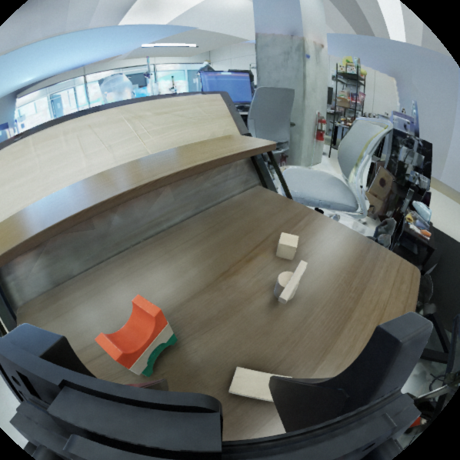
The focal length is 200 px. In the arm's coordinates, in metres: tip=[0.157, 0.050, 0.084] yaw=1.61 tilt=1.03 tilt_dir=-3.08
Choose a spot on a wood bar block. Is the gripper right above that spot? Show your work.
Wood bar block: pixel (300, 269)
Spot straight below the gripper: (221, 394)
Gap right in the picture: about 0.109 m
Gap up in the picture: about 0.134 m
Picture right, in the arm's axes = (cos(yaw), sin(yaw)) = (cos(1.61), sin(1.61)) = (-0.039, 0.999)
Picture up, in the arm's axes = (-sin(yaw), cos(yaw)) = (-0.999, -0.039)
Move = gap right * picture right + gap up * picture up = 0.109 * (-0.039, 0.999) + 0.134 * (-0.999, -0.039) = (-0.138, 0.104) m
New position = tip + move = (0.157, 0.050) + (-0.138, 0.104) = (0.019, 0.154) m
Length of the move = sqrt((-0.138)^2 + 0.104^2) = 0.173 m
Lined up (within 0.02 m)? 0.173 >= 0.02, so no
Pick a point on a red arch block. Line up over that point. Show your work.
Red arch block: pixel (142, 318)
Spot straight below the gripper: (221, 394)
Gap right in the picture: about -0.066 m
Gap up in the picture: about 0.057 m
Picture right, in the arm's axes = (cos(yaw), sin(yaw)) = (cos(1.61), sin(1.61)) = (-0.039, 0.999)
Picture up, in the arm's axes = (-sin(yaw), cos(yaw)) = (-0.999, -0.039)
Move = gap right * picture right + gap up * picture up = -0.066 * (-0.039, 0.999) + 0.057 * (-0.999, -0.039) = (-0.054, -0.068) m
New position = tip + move = (0.157, 0.050) + (-0.054, -0.068) = (0.103, -0.018) m
Length of the move = sqrt((-0.054)^2 + (-0.068)^2) = 0.087 m
Lined up before the move (within 0.02 m)? 0.087 >= 0.02, so no
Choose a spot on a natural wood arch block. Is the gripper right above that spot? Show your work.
Natural wood arch block: pixel (163, 338)
Spot straight below the gripper: (221, 394)
Gap right in the picture: about -0.054 m
Gap up in the picture: about 0.051 m
Picture right, in the arm's axes = (cos(yaw), sin(yaw)) = (cos(1.61), sin(1.61)) = (-0.039, 0.999)
Picture up, in the arm's axes = (-sin(yaw), cos(yaw)) = (-0.999, -0.039)
Move = gap right * picture right + gap up * picture up = -0.054 * (-0.039, 0.999) + 0.051 * (-0.999, -0.039) = (-0.049, -0.056) m
New position = tip + move = (0.157, 0.050) + (-0.049, -0.056) = (0.108, -0.006) m
Length of the move = sqrt((-0.049)^2 + (-0.056)^2) = 0.074 m
Lined up (within 0.02 m)? 0.074 >= 0.02, so no
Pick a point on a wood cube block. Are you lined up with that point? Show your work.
Wood cube block: pixel (291, 242)
Spot straight below the gripper: (221, 394)
Gap right in the picture: about 0.120 m
Gap up in the picture: about 0.197 m
Picture right, in the arm's axes = (cos(yaw), sin(yaw)) = (cos(1.61), sin(1.61)) = (-0.039, 0.999)
Picture up, in the arm's axes = (-sin(yaw), cos(yaw)) = (-0.999, -0.039)
Move = gap right * picture right + gap up * picture up = 0.120 * (-0.039, 0.999) + 0.197 * (-0.999, -0.039) = (-0.201, 0.112) m
New position = tip + move = (0.157, 0.050) + (-0.201, 0.112) = (-0.044, 0.162) m
Length of the move = sqrt((-0.201)^2 + 0.112^2) = 0.230 m
Lined up (within 0.02 m)? 0.230 >= 0.02, so no
